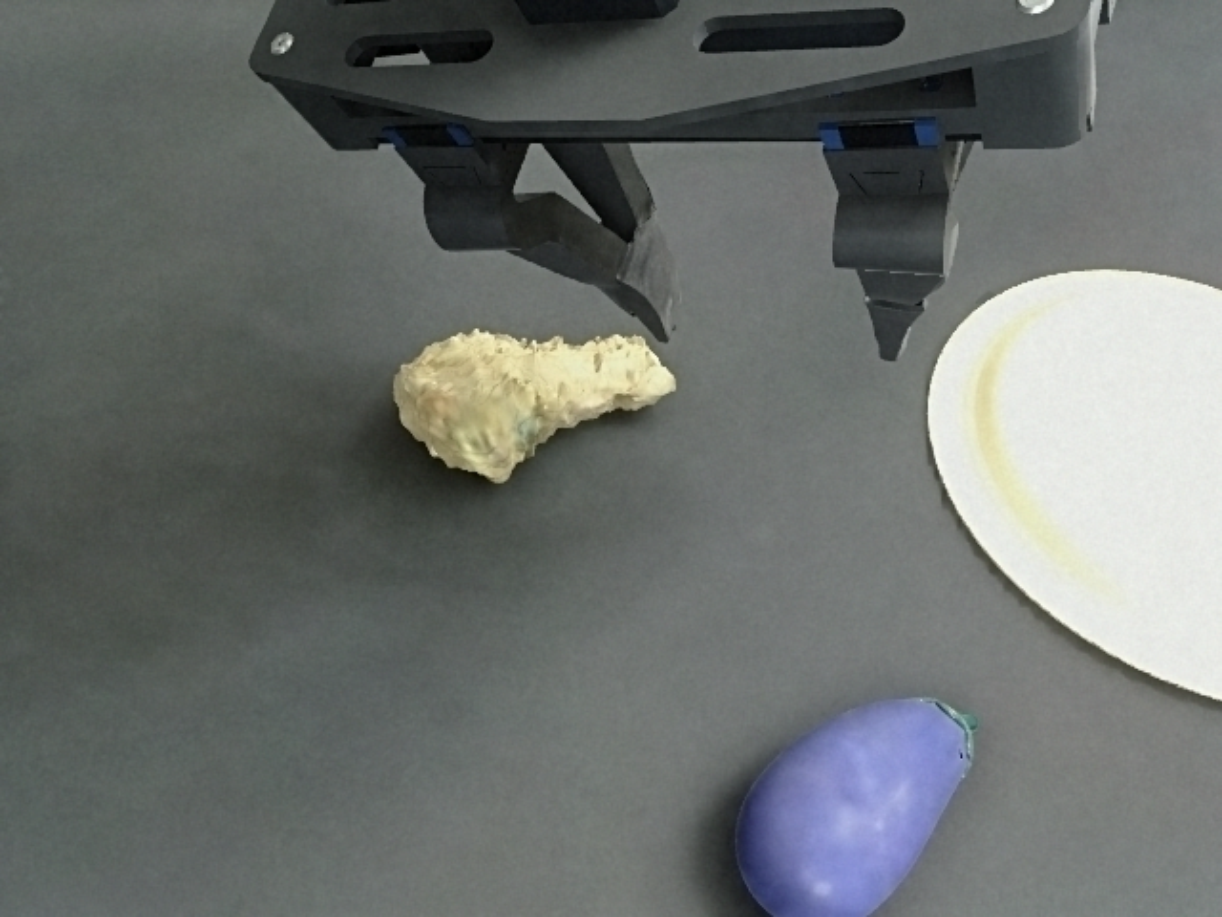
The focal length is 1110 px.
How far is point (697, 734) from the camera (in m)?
0.292
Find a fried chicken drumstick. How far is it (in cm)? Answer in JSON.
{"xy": [474, 405], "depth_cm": 31.4}
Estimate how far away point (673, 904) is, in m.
0.265
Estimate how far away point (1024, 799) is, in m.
0.289
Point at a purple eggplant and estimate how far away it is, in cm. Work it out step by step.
Pixel: (858, 780)
Edges: (776, 758), (923, 844)
Apparent span = √((923 - 776)² + (844 - 758)²) = 170 px
Physical span ≈ 3.7 cm
Depth = focal length · physical span / apparent span = 1110 · 3.7 / 170 = 24.2 cm
